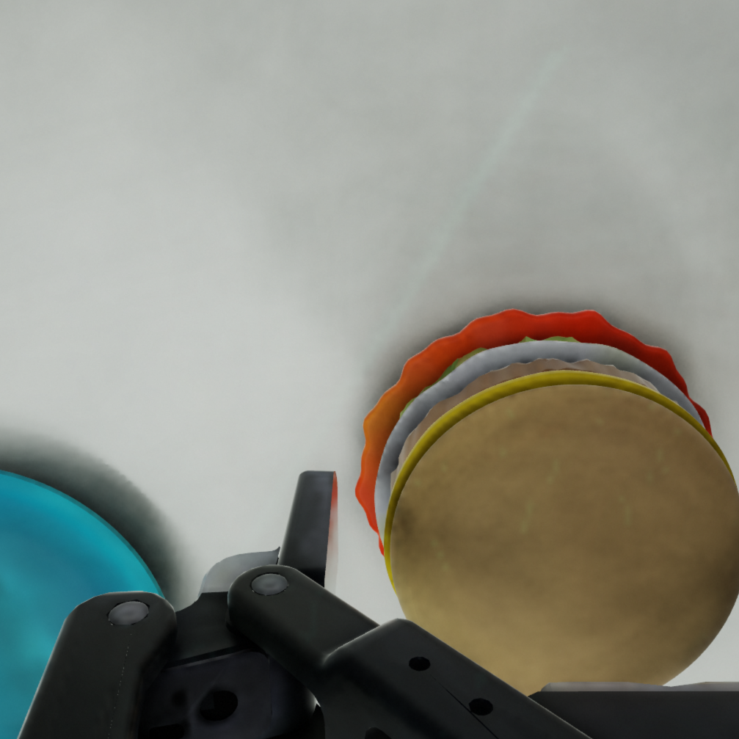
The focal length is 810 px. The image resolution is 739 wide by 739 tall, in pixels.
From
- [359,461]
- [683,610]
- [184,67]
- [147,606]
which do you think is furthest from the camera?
[359,461]

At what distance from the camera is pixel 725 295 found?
187 mm

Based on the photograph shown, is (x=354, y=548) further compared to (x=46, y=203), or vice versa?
(x=354, y=548)

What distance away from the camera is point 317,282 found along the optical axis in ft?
0.613

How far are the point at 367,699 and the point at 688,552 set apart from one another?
75mm

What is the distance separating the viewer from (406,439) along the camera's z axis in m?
0.170

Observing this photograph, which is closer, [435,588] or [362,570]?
[435,588]

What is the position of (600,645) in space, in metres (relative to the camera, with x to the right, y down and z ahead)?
(0.040, 0.048, 0.142)

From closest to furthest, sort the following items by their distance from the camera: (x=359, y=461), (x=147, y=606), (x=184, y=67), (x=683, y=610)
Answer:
(x=147, y=606)
(x=683, y=610)
(x=184, y=67)
(x=359, y=461)

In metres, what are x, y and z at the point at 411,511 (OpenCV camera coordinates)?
(0.008, 0.026, 0.147)

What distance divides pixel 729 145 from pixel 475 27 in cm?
6.1

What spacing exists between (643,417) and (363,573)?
0.316 ft

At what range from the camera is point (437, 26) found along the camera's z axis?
6.69 inches

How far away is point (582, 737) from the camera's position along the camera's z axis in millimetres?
80

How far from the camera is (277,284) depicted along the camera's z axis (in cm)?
18.7

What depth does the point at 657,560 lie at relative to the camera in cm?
13.8

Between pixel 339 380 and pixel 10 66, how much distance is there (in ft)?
0.323

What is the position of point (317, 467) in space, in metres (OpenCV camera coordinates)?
(-0.013, 0.024, 0.201)

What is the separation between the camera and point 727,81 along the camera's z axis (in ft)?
0.568

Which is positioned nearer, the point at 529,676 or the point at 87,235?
the point at 529,676

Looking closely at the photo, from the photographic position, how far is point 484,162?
0.178m

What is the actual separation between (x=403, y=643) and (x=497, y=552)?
4.9 centimetres

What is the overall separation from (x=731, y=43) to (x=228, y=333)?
4.95 inches
